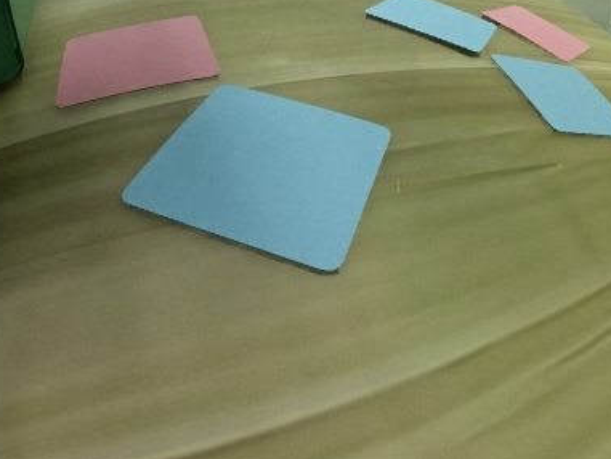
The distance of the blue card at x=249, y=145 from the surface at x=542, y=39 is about 0.259m.
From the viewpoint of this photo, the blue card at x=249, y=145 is 0.164m away.
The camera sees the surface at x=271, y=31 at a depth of 0.233m.
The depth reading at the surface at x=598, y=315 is 0.129m.
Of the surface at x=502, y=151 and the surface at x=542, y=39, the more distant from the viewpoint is the surface at x=542, y=39.
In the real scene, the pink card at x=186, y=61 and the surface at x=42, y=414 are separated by 0.167m, point to point.
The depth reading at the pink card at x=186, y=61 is 0.202m.
